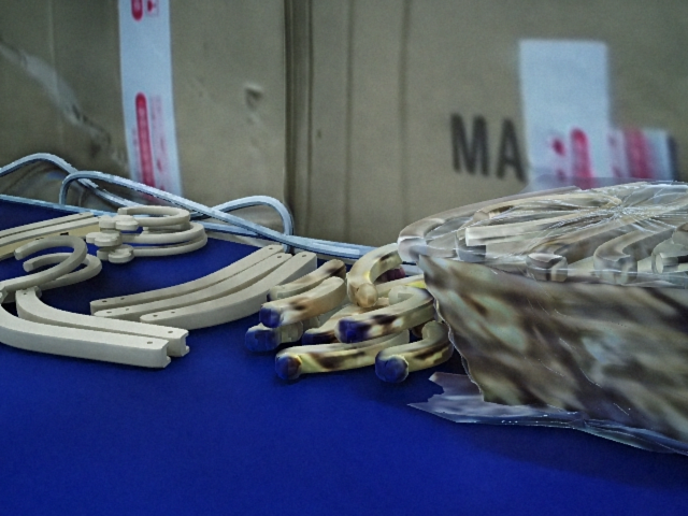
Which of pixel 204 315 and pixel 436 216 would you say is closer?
pixel 436 216

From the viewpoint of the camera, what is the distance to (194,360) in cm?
54.5

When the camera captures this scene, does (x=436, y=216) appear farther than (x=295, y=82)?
No

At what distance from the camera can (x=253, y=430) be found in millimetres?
472

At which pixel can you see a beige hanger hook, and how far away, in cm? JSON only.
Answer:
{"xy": [124, 225], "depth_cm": 68.6}

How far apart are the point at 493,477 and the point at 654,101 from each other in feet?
0.771

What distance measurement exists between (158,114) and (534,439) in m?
0.411

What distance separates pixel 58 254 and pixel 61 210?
0.126 meters

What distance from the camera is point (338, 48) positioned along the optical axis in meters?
0.668

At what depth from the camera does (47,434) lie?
47.4cm

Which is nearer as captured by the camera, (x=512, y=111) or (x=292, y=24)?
(x=512, y=111)

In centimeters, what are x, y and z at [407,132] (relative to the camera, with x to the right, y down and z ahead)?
(3.5, -6.9, 65.6)

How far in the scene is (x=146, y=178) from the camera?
2.643ft

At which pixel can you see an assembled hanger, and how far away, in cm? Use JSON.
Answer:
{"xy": [91, 346], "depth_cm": 54.4}

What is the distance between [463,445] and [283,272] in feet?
0.670

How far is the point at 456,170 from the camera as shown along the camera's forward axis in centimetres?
64.7

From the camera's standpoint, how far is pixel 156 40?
0.769 metres

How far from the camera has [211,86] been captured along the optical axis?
2.480 ft

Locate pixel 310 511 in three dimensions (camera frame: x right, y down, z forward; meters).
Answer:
(-0.012, 0.087, 0.410)
